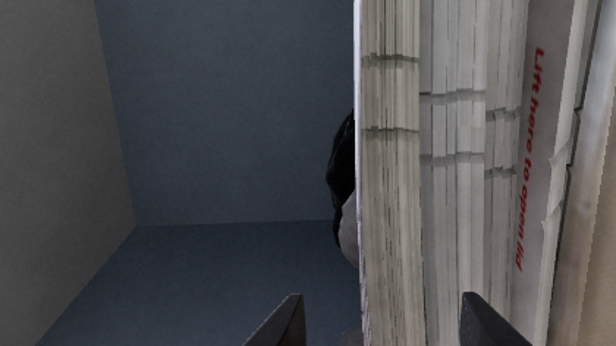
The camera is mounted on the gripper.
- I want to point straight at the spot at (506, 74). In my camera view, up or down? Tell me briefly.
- That's a move up.
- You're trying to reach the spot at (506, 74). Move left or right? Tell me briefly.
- Right.
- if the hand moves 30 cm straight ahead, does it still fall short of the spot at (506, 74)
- nope
